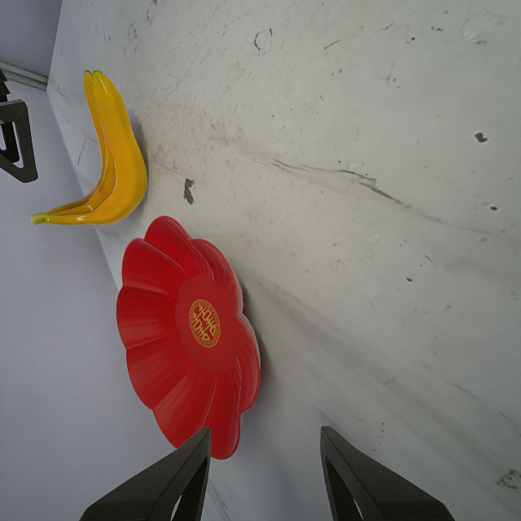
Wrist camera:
To line the gripper up with the surface at column 254, row 261, it should move 0.9cm to the left and 8.9cm up.
To reach the red flower-shaped fruit bowl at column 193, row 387, the hand has to go left.
In the wrist camera frame, the gripper points at the surface at column 148, row 80 by going up.
The red flower-shaped fruit bowl has a depth from the camera of 33.2cm.
